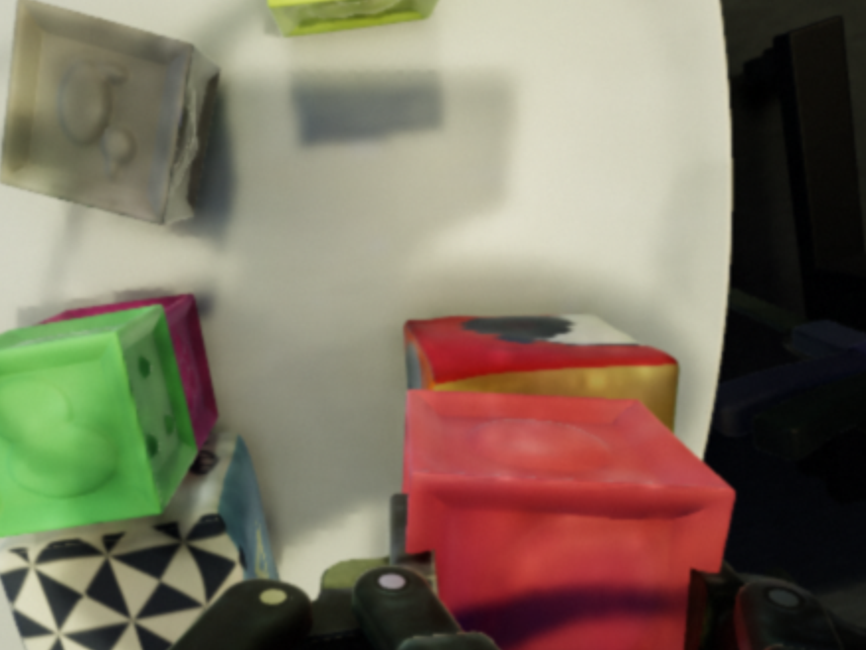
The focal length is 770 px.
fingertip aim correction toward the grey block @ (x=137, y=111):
left by 0.108 meters / up by 0.094 meters
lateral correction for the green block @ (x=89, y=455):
left by 0.112 meters
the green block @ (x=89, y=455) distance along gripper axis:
0.045 meters
